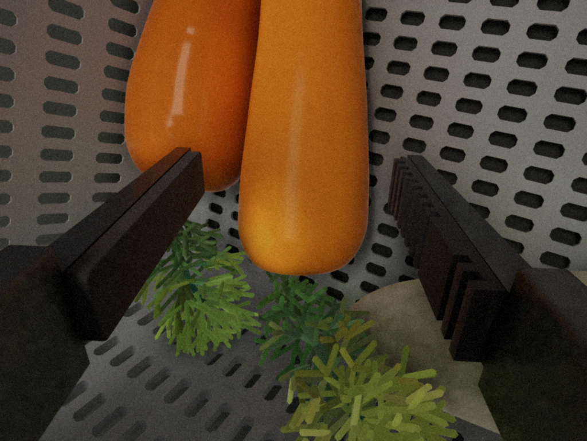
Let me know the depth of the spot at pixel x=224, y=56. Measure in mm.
111

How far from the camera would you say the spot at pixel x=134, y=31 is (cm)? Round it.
17

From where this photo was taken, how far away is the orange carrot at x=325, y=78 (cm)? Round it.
10

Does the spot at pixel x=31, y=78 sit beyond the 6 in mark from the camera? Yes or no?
no

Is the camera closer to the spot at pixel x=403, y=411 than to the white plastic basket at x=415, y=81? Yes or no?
yes

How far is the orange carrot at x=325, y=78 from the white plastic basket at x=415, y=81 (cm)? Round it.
3

